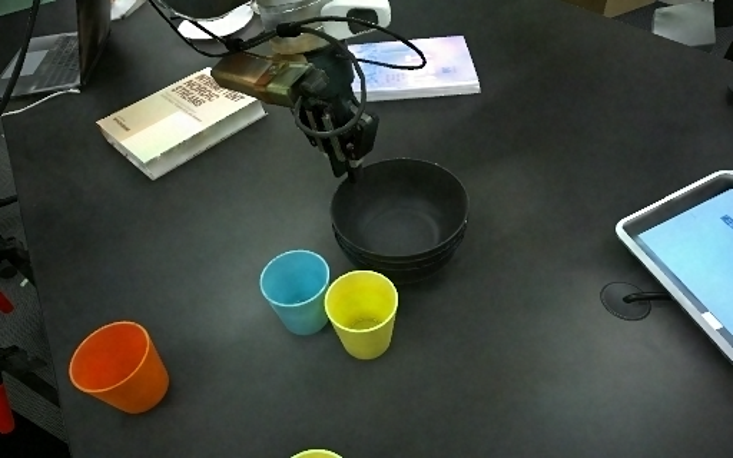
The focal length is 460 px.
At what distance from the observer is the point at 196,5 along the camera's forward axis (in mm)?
392

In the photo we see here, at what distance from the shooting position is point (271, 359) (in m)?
0.54

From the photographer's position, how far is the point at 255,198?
0.73 metres

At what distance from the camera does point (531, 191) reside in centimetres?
69.7

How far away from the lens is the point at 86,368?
0.48 m

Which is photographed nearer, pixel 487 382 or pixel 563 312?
pixel 487 382

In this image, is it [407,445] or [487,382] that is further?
[487,382]

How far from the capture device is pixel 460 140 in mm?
792

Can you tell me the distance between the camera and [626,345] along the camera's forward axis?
0.52 meters

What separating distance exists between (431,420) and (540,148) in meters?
0.49

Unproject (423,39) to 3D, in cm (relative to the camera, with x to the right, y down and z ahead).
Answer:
(12.5, -41.8, 102.2)

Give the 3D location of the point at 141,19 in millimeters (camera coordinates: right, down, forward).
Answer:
(-613, -570, 1261)

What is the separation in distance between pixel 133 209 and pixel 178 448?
40.4 centimetres

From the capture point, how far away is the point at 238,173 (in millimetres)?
777

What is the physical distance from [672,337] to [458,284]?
24.2cm

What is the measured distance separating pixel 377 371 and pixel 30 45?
1.25m

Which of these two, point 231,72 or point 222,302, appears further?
point 222,302
